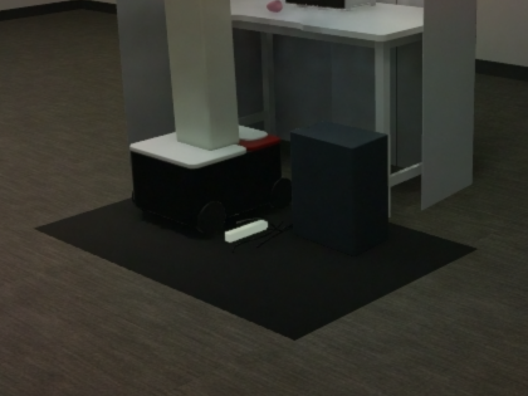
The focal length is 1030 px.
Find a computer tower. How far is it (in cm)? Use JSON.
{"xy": [346, 221], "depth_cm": 369.3}
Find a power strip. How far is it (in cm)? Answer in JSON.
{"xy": [234, 235], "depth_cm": 387.2}
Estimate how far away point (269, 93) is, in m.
5.058
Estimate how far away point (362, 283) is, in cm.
349.1
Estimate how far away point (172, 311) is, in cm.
331.5
